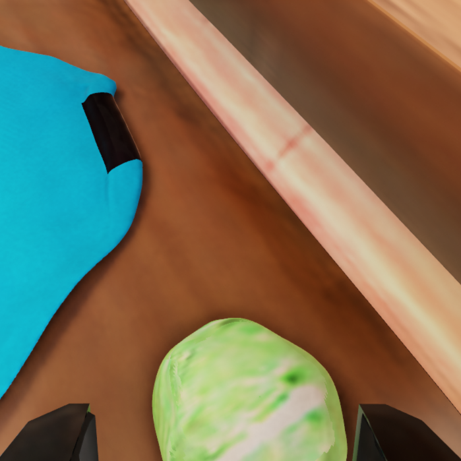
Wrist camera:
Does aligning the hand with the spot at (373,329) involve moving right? yes
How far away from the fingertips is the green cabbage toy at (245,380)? approx. 3.5 cm
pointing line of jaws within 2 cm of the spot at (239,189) no
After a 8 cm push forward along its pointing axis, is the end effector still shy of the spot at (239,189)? yes
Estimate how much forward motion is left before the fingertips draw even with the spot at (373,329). approx. 7.7 cm
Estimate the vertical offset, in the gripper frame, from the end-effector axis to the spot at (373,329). down 1.2 cm
